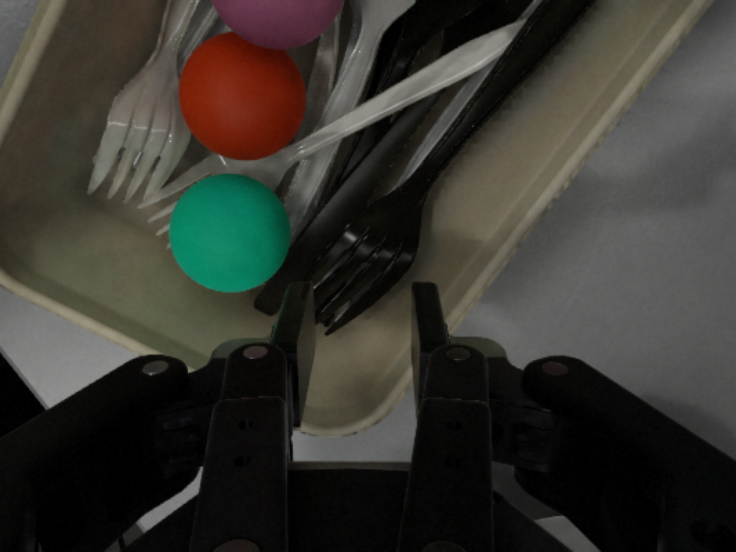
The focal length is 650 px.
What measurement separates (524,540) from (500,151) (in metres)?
0.155

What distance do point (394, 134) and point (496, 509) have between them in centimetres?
15.1

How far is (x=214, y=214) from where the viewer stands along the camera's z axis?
0.659 ft

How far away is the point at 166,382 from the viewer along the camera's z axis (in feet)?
0.400

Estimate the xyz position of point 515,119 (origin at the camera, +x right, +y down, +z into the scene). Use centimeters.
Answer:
(5.0, -5.3, 21.9)

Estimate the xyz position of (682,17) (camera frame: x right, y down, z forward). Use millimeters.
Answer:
(88, -73, 180)

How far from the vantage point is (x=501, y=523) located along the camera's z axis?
9.1 centimetres

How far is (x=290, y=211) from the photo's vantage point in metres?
0.233

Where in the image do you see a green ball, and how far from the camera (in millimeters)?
(220,250), 201 millimeters

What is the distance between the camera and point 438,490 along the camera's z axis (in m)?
0.088

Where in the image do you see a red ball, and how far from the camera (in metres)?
(225, 82), 0.188 metres

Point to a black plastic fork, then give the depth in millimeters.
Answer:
(370,232), 220 millimeters

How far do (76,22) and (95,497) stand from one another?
130mm

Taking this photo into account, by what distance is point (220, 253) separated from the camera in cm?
20.2

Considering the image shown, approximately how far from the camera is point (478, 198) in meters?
0.221

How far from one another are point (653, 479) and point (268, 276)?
5.66 inches

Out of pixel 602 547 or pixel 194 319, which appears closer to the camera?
pixel 602 547

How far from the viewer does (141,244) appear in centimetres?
23.3

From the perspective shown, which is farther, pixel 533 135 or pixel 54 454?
pixel 533 135

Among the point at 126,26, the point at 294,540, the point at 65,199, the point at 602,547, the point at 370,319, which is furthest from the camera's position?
the point at 370,319

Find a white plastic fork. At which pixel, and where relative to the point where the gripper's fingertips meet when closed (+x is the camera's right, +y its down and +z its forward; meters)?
(141, 127), offset (-0.070, -0.058, 0.028)
